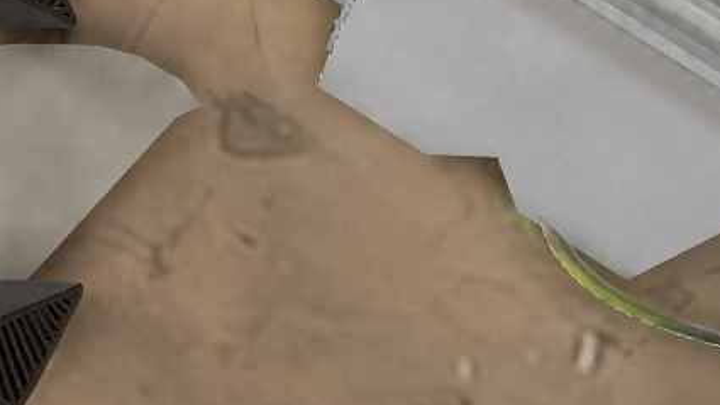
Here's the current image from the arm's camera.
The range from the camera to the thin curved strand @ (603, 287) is 18.3 centimeters.
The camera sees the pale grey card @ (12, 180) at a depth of 18.3 centimeters.
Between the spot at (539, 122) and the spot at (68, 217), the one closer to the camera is the spot at (539, 122).
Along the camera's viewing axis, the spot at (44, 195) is 18.3 centimeters out.
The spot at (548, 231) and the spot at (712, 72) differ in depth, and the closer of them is the spot at (712, 72).
